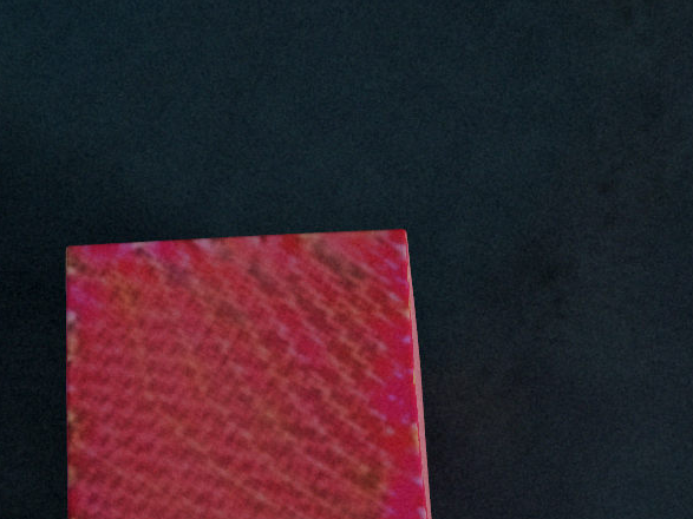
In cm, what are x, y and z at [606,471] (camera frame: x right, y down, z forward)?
(5.6, 4.6, 58.8)

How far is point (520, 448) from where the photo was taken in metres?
0.591

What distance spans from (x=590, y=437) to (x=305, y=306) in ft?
0.296

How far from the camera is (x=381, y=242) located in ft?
1.762

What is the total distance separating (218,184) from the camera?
0.623 meters

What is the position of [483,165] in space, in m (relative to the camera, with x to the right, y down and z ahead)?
(0.031, -0.021, 0.622)

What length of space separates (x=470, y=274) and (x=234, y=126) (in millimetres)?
66

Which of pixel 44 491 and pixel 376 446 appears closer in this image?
pixel 376 446

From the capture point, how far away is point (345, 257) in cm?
53.6

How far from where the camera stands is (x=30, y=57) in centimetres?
64.1

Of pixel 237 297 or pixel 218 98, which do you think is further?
pixel 218 98

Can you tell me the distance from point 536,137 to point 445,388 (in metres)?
0.066

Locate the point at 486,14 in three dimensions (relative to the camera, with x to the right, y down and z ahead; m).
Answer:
(0.033, -0.057, 0.639)

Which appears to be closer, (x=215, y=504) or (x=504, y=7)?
(x=215, y=504)

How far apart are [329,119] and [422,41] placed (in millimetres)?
29

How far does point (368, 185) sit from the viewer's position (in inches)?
24.45

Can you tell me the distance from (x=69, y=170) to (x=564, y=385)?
4.91 inches

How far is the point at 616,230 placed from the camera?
24.12 inches

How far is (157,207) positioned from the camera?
2.039 ft

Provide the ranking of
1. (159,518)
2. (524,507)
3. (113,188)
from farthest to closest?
(113,188) → (524,507) → (159,518)

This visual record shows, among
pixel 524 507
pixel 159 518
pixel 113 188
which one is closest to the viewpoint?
pixel 159 518

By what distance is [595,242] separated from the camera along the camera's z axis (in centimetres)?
61.2

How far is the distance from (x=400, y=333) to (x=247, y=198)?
10.3cm
